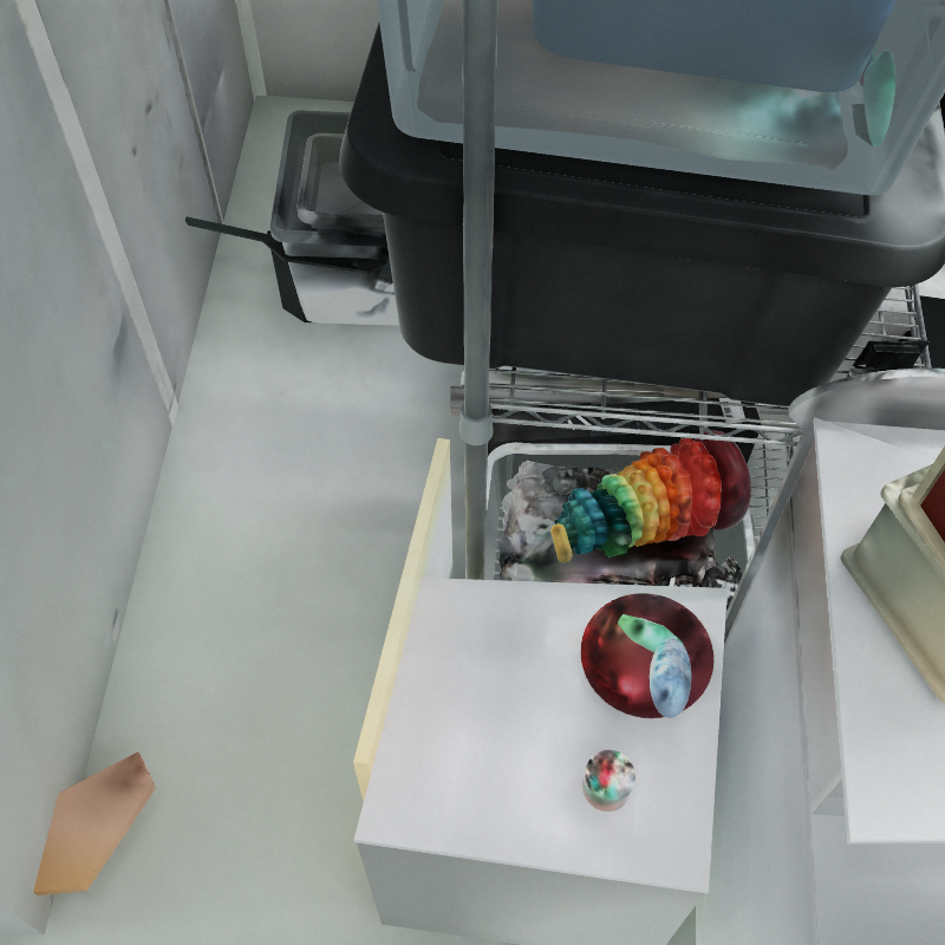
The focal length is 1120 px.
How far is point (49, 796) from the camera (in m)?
1.552
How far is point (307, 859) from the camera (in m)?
1.649
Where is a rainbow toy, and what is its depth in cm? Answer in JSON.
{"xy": [619, 509], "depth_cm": 158.6}
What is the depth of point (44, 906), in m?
1.556
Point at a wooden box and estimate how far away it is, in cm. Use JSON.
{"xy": [890, 554], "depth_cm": 98.9}
